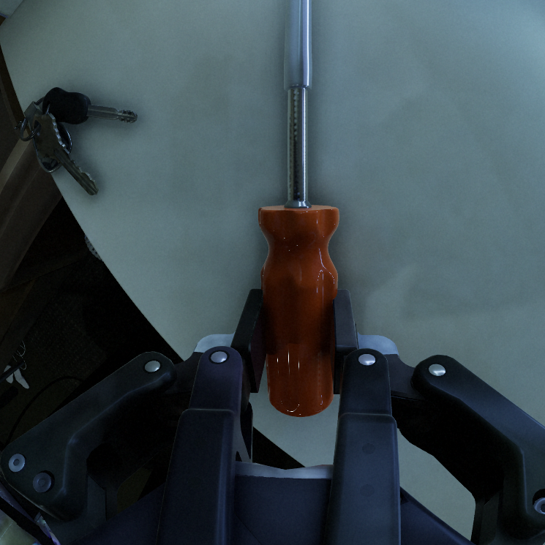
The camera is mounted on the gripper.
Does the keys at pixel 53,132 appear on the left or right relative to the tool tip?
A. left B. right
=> A
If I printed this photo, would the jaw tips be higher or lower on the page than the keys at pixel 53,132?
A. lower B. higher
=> A
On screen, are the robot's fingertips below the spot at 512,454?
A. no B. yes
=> A
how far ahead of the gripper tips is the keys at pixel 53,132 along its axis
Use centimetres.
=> 1.0 cm
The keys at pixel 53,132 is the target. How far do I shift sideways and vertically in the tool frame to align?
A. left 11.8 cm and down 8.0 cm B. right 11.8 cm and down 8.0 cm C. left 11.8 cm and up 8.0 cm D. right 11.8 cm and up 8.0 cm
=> C
